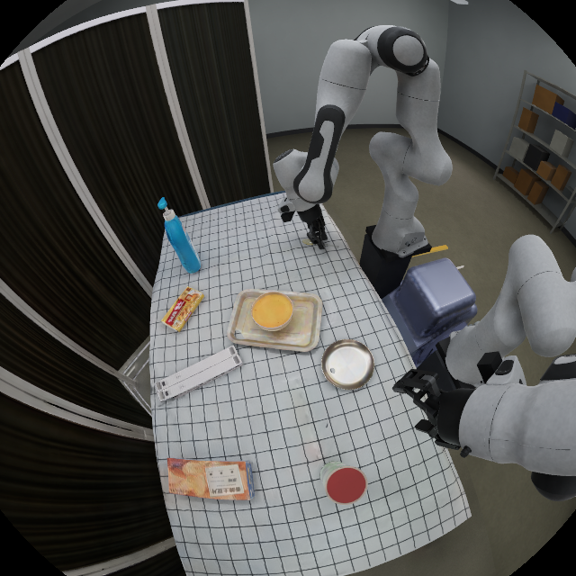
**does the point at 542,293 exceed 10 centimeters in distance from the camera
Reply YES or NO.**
YES.

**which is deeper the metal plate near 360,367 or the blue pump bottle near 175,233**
blue pump bottle

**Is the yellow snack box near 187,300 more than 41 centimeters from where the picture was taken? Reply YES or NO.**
YES.

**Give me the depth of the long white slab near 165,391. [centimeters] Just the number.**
57.9

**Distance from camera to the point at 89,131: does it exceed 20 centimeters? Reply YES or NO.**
YES.

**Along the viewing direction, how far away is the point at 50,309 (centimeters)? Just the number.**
72.6

